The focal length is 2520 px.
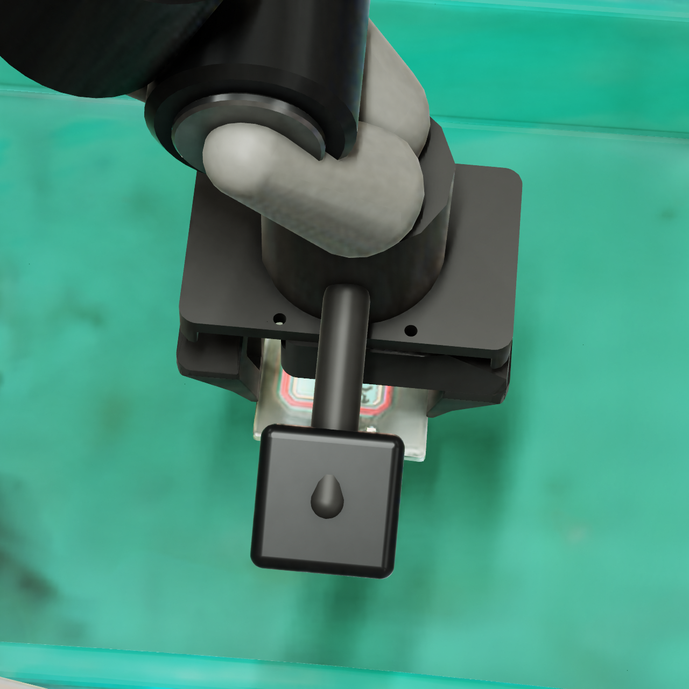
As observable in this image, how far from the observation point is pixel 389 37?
95.8cm

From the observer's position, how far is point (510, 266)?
776 mm

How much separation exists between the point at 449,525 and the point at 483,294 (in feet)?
0.544

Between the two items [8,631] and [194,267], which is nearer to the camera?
[194,267]

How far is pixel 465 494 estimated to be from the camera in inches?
36.31

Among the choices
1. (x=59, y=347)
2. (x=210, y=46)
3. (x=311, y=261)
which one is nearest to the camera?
(x=210, y=46)

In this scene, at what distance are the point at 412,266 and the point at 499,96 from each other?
0.253m

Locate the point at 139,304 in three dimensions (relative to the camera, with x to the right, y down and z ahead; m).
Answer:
(-0.078, -0.015, 0.956)

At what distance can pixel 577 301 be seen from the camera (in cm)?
96.2

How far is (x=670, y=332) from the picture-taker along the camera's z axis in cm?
95.6

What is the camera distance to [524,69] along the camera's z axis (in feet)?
3.178

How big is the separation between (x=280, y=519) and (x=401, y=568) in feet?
0.616

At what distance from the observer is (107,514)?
0.914m

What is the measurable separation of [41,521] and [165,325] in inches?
3.61

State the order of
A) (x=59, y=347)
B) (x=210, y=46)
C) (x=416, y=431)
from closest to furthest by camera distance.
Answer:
(x=210, y=46), (x=416, y=431), (x=59, y=347)

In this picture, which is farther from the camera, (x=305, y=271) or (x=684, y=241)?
(x=684, y=241)

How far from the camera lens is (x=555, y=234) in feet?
3.200

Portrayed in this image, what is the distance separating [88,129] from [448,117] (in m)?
0.142

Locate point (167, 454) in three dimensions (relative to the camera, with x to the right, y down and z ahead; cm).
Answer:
(-6.5, 4.0, 92.6)

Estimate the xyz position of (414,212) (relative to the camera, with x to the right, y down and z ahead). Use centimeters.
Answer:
(2.0, -3.8, 71.9)

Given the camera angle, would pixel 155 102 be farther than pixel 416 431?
No

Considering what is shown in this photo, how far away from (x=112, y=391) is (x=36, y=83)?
0.451ft

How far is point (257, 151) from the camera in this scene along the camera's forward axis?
667 mm
